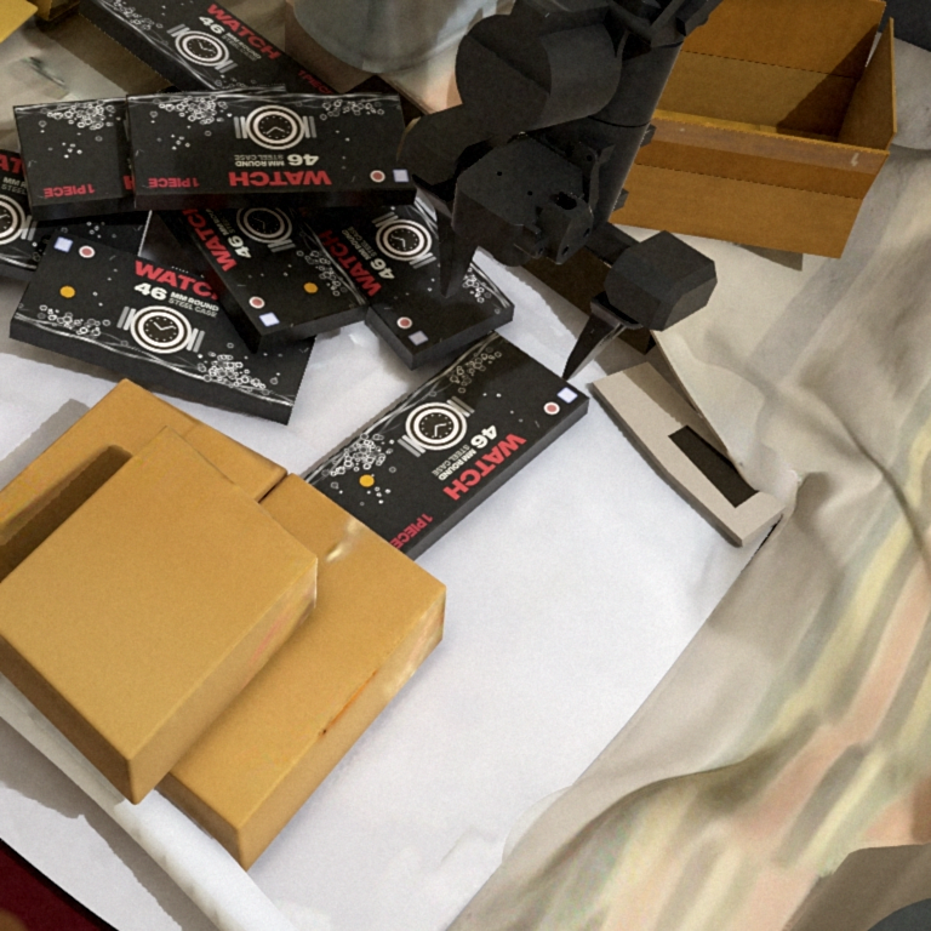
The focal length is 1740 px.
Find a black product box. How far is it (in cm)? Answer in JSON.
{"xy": [435, 438], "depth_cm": 108.2}
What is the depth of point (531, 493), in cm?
108.2
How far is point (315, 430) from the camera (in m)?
1.103
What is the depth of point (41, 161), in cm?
111.4
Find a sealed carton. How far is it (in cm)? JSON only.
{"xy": [172, 630], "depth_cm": 87.8}
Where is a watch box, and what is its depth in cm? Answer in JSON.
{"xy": [226, 148], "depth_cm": 112.3}
